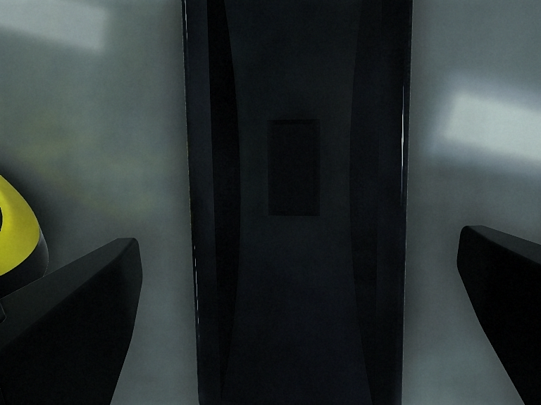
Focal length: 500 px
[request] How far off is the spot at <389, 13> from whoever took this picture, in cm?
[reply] 10.0 centimetres
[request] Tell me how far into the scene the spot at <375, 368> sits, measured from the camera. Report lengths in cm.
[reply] 11.2 centimetres
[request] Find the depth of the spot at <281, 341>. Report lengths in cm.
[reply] 11.6 centimetres
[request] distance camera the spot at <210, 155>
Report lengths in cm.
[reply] 11.1 centimetres
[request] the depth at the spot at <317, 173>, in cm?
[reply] 10.9 centimetres
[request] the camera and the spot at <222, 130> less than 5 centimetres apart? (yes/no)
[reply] no
